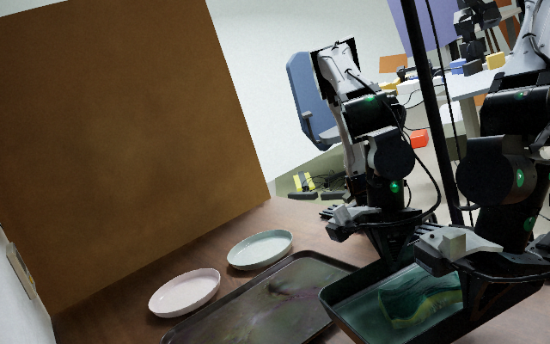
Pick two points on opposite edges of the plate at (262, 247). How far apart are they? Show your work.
Physical size ≈ 18.4 cm
Edge pixels: (228, 262), (292, 237)
Size in pixels = √((292 − 228)² + (262 − 237)²) = 69 px
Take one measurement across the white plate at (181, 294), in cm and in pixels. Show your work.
Physical size ≈ 18.3 cm
Edge pixels: (150, 311), (219, 276)
Size in pixels = √((219 − 150)² + (311 − 276)²) = 77 px
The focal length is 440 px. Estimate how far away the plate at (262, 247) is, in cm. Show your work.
Depth = focal length × physical size ÷ size in pixels = 440 × 18.4 ÷ 69 = 117.3 cm
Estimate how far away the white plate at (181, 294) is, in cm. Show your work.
Depth = focal length × physical size ÷ size in pixels = 440 × 18.3 ÷ 77 = 104.6 cm
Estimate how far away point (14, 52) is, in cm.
115.0
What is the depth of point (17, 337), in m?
0.667
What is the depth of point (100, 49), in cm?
125.8
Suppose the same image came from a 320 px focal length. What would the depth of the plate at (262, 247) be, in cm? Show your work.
Depth = focal length × physical size ÷ size in pixels = 320 × 18.4 ÷ 69 = 85.3 cm
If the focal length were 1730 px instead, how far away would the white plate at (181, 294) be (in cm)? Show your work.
Depth = focal length × physical size ÷ size in pixels = 1730 × 18.3 ÷ 77 = 411.2 cm
